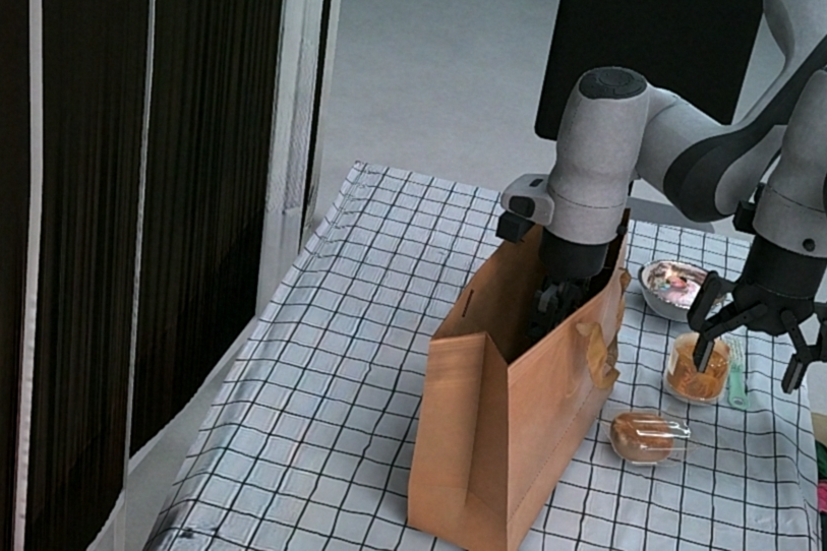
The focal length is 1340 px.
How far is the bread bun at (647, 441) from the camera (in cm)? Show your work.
Actual size ≈ 7.4 cm
Endpoints: (645, 408), (650, 465)
Apparent size = √((650 - 645)² + (465 - 408)²) = 57 px
Distance = focal length × actual size / apparent size = 1340 × 7.4 / 57 = 174.0 cm
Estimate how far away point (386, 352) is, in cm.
178.3
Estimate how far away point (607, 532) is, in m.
1.54
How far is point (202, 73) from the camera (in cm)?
204.6
